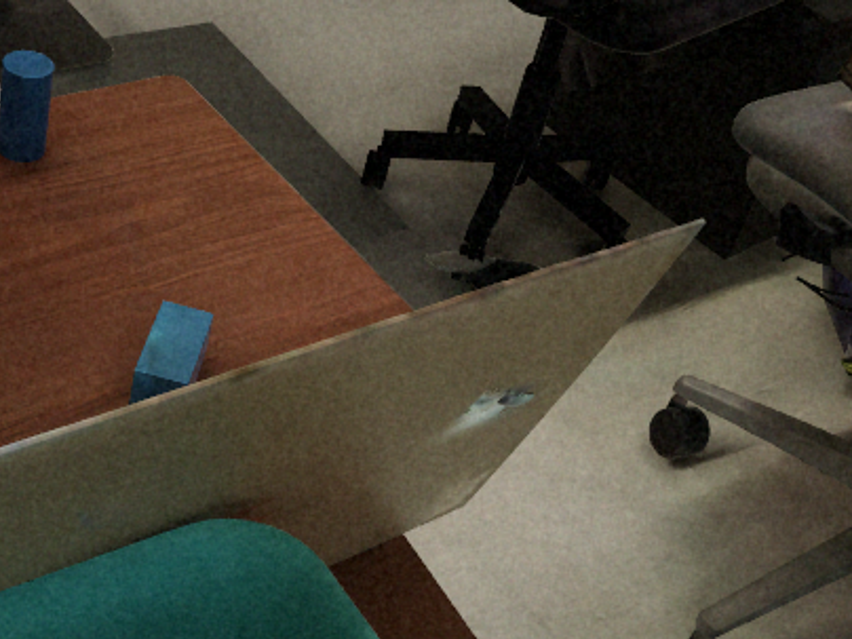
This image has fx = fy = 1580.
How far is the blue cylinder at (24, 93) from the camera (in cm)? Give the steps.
True size ≈ 6.7 cm
Edges: (18, 162), (29, 50)
Size in pixels = √((29 − 18)² + (162 − 50)²) = 113 px
Distance from the camera = focal length × true size / size in pixels = 1580 × 6.7 / 113 = 93.7 cm
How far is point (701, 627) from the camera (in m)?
1.715
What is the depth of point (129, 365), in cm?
85.1
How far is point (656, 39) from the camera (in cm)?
186.0
